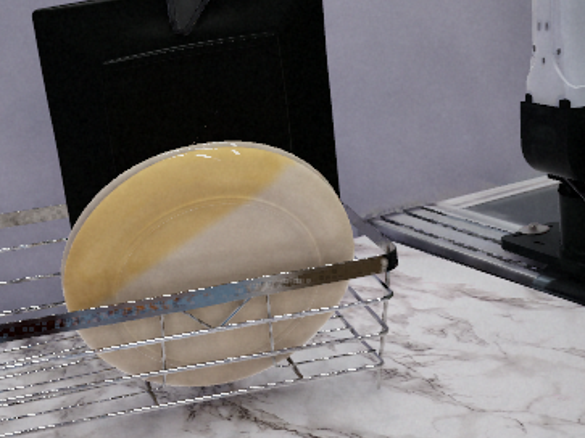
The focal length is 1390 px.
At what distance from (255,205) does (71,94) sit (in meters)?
0.16

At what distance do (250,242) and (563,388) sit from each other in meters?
0.25

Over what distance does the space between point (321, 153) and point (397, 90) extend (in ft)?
1.51

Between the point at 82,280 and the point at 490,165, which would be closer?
the point at 82,280

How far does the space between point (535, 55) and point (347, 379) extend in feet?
1.09

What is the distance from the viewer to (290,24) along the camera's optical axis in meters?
0.99

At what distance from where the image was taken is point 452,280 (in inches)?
49.83

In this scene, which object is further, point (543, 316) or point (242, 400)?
point (543, 316)

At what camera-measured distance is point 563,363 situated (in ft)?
3.45

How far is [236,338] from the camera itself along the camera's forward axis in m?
1.01

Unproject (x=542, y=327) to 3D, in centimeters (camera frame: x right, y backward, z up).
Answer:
(20.3, -112.9, -8.8)

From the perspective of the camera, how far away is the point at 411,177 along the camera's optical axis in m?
1.52

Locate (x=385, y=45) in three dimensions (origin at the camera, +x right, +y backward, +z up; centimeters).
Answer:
(9.9, -146.9, 18.3)

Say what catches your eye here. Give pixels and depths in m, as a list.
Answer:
- metal dish rack [307,279]: 0.968 m

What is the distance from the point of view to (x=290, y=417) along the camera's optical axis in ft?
3.30

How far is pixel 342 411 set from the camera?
1.01m

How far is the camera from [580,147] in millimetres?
1169

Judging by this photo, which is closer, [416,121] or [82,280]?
[82,280]
